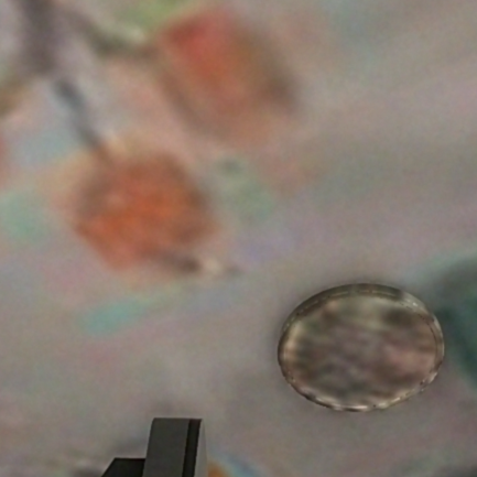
how wide the coin at pixel (337, 326) is? Give it in m. Tell me briefly. Answer: Just about 0.025 m.
